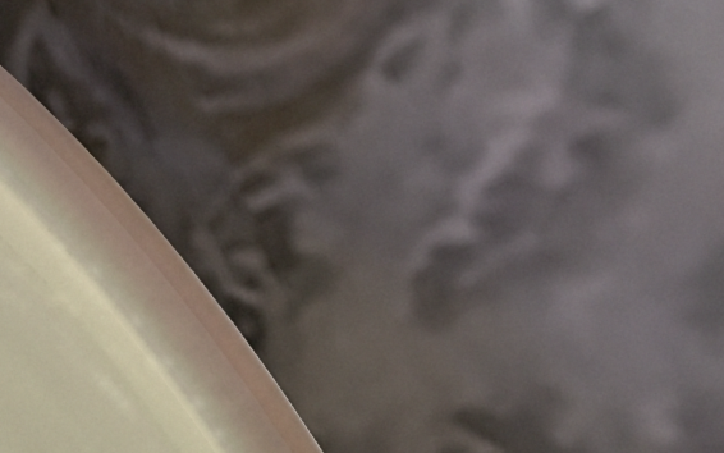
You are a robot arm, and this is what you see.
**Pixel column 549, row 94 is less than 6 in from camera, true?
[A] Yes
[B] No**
A

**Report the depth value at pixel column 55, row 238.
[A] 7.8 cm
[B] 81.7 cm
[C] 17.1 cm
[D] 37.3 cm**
A

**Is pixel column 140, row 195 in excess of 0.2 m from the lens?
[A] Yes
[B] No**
B

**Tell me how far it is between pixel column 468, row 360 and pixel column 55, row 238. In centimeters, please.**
2.6 cm

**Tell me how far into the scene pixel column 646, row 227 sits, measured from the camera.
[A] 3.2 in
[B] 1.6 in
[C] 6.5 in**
A

